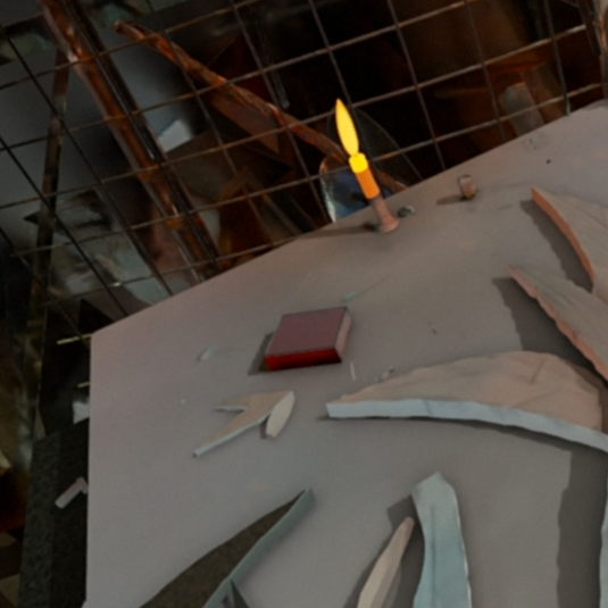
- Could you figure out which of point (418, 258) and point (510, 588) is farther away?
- point (418, 258)
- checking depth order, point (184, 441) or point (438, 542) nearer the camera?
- point (438, 542)
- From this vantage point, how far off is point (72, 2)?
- approximately 61.8 centimetres
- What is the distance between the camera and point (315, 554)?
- approximately 41.1 centimetres
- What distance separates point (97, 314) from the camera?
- approximately 85.8 centimetres
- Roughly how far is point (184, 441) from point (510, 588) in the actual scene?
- approximately 23.2 centimetres
